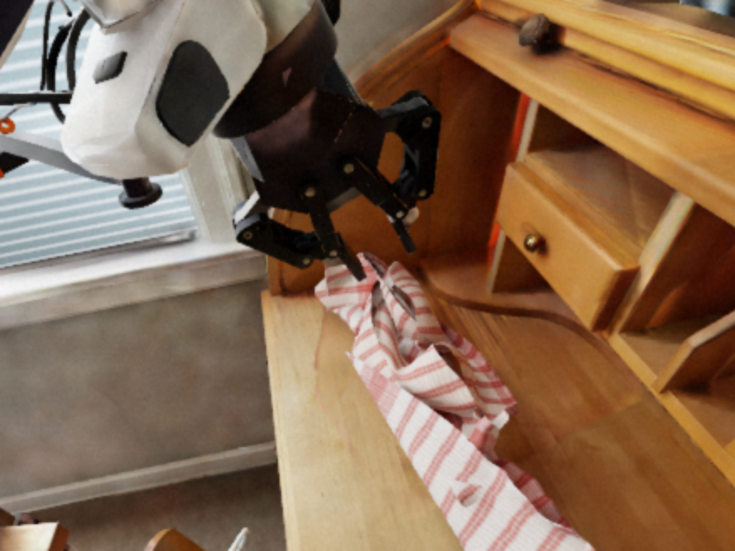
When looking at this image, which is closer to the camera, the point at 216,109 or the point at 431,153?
the point at 216,109

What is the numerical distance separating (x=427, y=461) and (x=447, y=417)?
6.9 centimetres

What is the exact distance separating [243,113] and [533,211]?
0.411 metres

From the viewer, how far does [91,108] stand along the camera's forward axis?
0.146 m

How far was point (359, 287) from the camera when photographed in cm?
62.6

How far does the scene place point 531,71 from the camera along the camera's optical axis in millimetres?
415

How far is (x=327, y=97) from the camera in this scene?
19.6 cm

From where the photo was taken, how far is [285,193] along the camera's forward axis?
24.8 centimetres

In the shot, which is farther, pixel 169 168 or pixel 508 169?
pixel 508 169

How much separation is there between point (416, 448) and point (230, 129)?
0.390 metres

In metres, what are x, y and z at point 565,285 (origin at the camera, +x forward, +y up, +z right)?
(0.488, -0.012, 0.201)

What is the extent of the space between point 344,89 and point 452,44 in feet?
1.311

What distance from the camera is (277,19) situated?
158mm

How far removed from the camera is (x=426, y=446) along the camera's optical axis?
45.9 cm

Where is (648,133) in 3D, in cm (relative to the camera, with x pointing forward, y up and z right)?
(31.2, 9.1, 17.6)

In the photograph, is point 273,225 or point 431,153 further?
point 273,225

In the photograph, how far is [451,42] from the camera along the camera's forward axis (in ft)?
1.790
